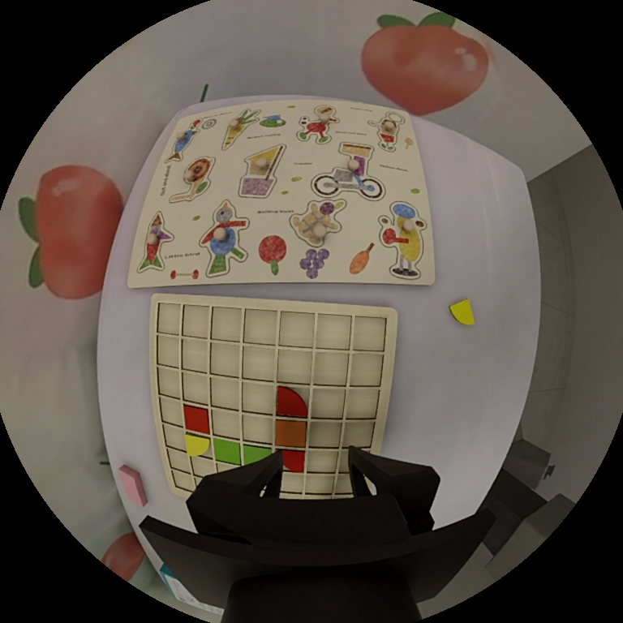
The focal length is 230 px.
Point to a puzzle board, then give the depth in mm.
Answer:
(297, 259), 172 mm

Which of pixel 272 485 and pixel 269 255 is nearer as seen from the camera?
pixel 272 485

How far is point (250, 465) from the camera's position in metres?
0.086

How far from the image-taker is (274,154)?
175mm

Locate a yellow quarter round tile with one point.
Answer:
(460, 314)

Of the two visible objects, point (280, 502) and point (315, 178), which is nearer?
point (280, 502)

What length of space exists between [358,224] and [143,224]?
0.208 metres

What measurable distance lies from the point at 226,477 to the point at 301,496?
154mm

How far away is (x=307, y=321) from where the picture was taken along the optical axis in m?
0.171

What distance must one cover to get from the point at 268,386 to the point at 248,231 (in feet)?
0.413

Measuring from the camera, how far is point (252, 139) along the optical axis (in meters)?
0.175

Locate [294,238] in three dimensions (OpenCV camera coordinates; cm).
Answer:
(-1.3, -5.8, 17.2)

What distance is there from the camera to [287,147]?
6.90 inches

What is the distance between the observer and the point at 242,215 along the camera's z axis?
0.566 ft

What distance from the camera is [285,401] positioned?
164mm

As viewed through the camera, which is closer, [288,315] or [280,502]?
[280,502]

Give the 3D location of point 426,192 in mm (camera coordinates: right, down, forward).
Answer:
(110, -113, 176)

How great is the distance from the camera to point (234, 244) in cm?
17.2

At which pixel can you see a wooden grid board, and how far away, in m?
(356, 345), 0.171 m

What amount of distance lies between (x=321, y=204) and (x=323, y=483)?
9.77 inches
